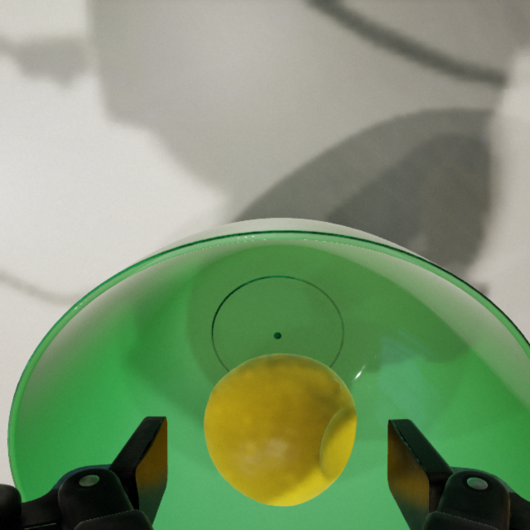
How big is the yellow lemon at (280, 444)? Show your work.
True span ≈ 5.6 cm
Edge pixels: (280, 353), (280, 505)
Span in pixels = 505 - 353 = 152 px
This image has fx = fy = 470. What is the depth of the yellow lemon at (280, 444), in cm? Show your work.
Distance = focal length × true span / span in pixels = 470 × 5.6 / 152 = 17.3 cm
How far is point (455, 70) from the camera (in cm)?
16.9
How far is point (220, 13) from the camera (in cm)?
16.3
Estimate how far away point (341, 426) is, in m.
0.18
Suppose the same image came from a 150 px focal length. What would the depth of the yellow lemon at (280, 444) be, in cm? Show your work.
Distance = focal length × true span / span in pixels = 150 × 5.6 / 152 = 5.5 cm
